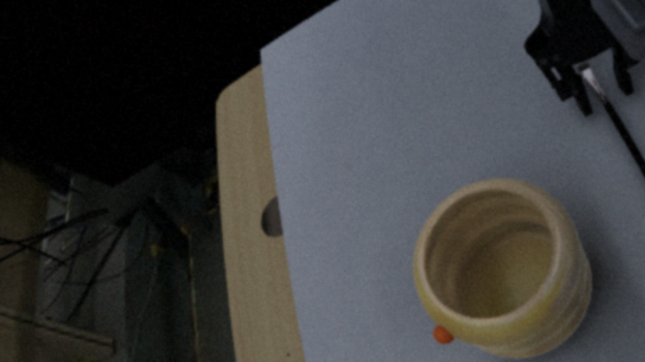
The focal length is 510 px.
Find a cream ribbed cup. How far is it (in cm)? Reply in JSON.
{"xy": [465, 270], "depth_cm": 38.6}
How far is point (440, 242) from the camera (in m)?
0.335
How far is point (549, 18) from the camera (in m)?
0.326
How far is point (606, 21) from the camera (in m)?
0.216
